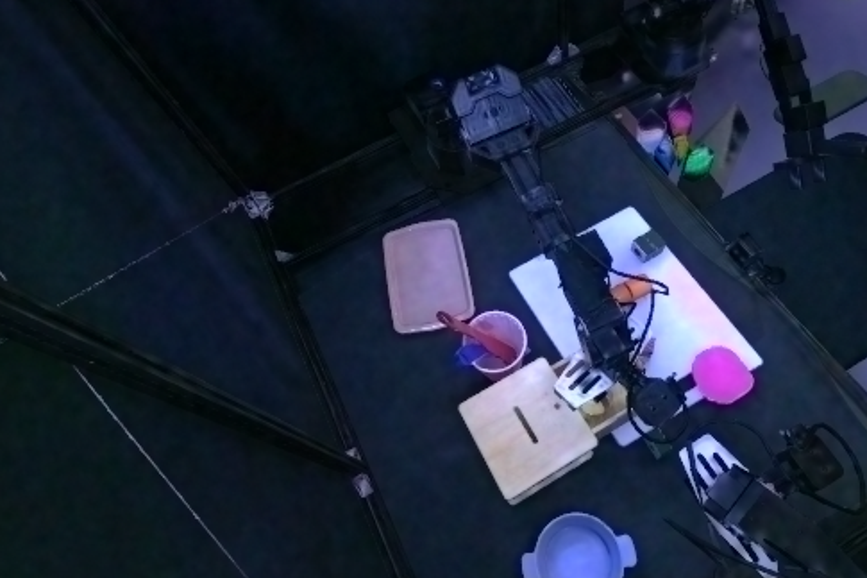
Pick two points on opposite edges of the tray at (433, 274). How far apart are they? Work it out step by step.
True span ≈ 15.2 cm
Opposite edges: (388, 282), (468, 269)
Apparent span = √((468 - 388)² + (282 - 269)²) = 81 px
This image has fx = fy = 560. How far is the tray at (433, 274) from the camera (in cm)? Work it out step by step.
Depth = focal length · true span / apparent span = 560 · 15.2 / 81 = 105.1 cm
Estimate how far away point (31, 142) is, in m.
0.47
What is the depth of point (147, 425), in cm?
41.6
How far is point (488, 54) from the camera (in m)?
1.23
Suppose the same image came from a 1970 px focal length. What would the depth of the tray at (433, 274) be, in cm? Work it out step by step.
Depth = focal length · true span / apparent span = 1970 · 15.2 / 81 = 369.7 cm
